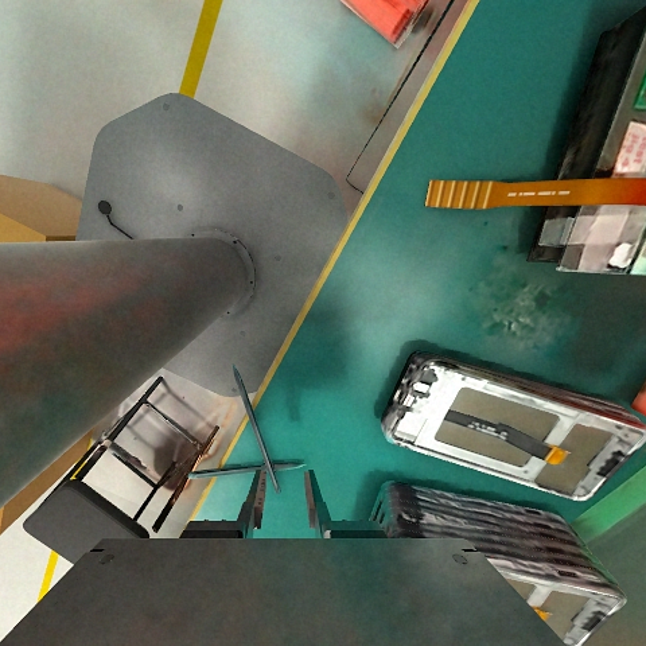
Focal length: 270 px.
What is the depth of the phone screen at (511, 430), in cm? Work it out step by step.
Actual size ≈ 17.0 cm
Endpoints: (399, 396), (622, 465)
Size in pixels = √((622 − 399)² + (465 − 396)²) = 233 px
Distance from the camera = focal length × actual size ÷ size in pixels = 270 × 17.0 ÷ 233 = 19.7 cm
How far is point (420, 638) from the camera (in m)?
0.069
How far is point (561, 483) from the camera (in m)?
0.205
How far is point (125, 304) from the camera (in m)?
0.213
